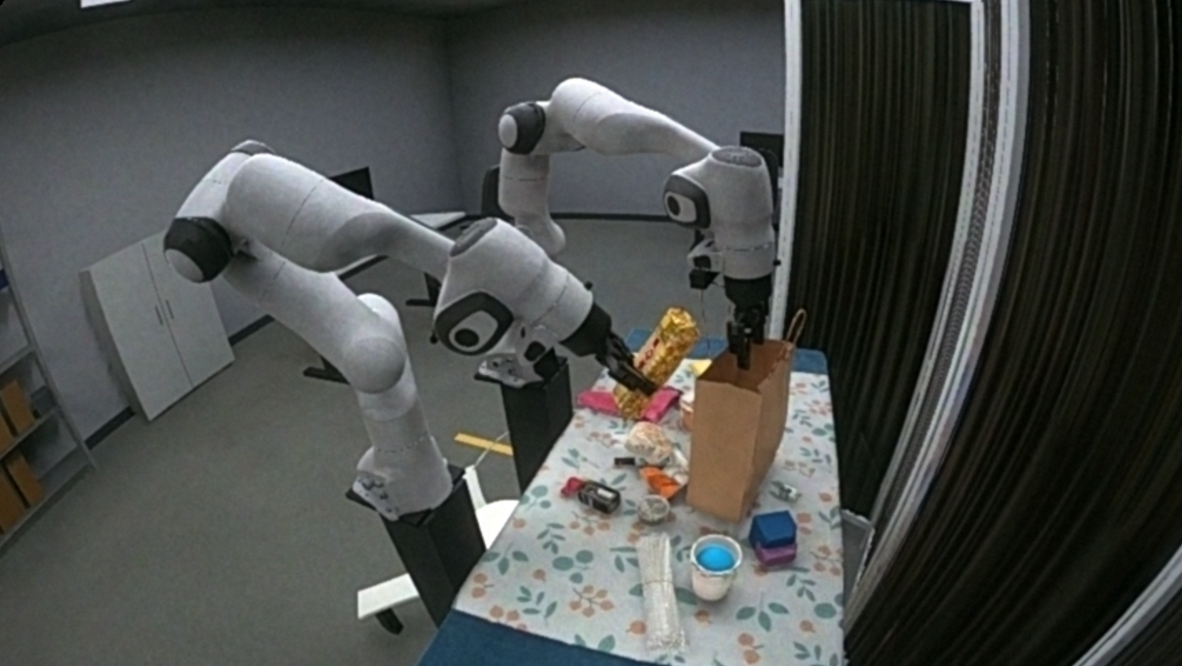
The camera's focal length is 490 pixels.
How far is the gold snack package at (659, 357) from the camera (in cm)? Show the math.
True span ≈ 18.0 cm
Edges: (619, 414), (690, 315)
Apparent span = sqrt((690 - 619)^2 + (414 - 315)^2) = 122 px
Distance from the camera = focal length * true span / apparent span = 490 * 18.0 / 122 = 72.3 cm
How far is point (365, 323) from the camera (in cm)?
65.9
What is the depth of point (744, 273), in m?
0.665
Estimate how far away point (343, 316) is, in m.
0.648
